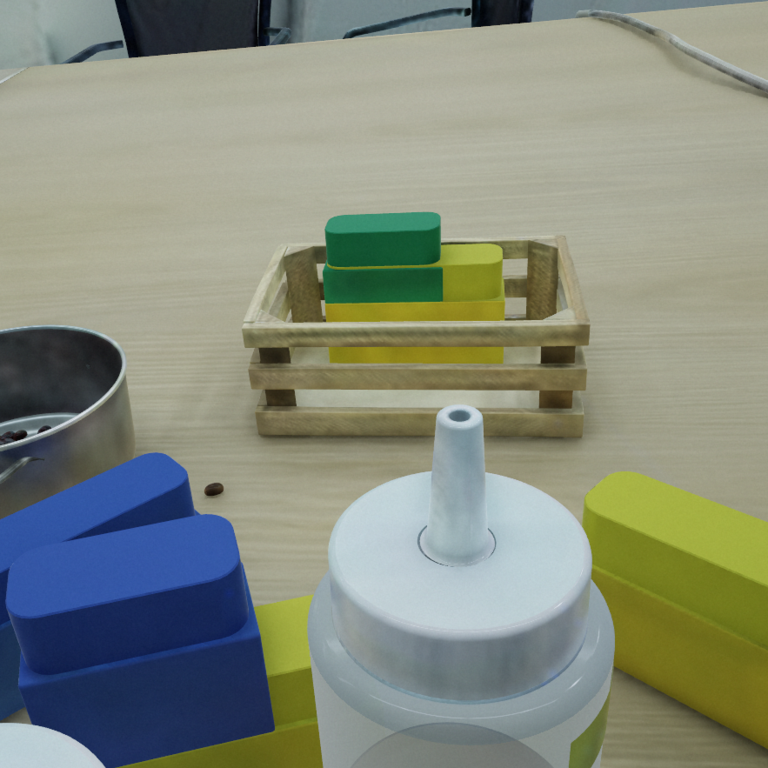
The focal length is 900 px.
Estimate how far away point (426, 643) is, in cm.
12.3
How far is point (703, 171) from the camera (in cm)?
72.7
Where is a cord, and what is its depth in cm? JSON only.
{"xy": [759, 85], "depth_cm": 90.2}
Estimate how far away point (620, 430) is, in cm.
42.8
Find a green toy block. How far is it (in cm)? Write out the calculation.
Location: (394, 237)
Edges: (327, 259), (440, 256)
Apparent size = √((440 - 327)² + (259 - 256)²) = 113 px
True size ≈ 5.9 cm
Distance = focal length × true size / apparent size = 900 × 5.9 / 113 = 47.0 cm
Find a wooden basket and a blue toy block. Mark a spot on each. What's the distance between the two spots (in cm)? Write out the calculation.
Wooden basket: at (318, 390), depth ≈ 48.1 cm
Blue toy block: at (123, 660), depth ≈ 23.0 cm
Offset in the image plane ≈ 9.8 cm
Depth offset = 48.1 - 23.0 = 25.1 cm
Distance = √(offset in the image plane² + depth offset²) = √(9.8² + 25.1²) = 26.9 cm
